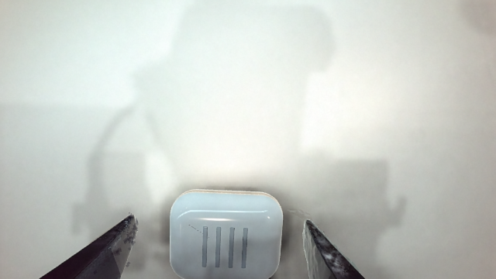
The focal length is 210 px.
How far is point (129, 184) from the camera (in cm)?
11.1
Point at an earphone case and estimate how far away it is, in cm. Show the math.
Position in the image: (211, 250)
Edges: (169, 234), (281, 234)
Apparent size = 281 - 169 = 112 px
Physical size ≈ 5.2 cm
Depth = focal length · physical size / apparent size = 210 · 5.2 / 112 = 9.8 cm
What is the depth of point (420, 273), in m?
0.122
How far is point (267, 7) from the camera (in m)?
0.102
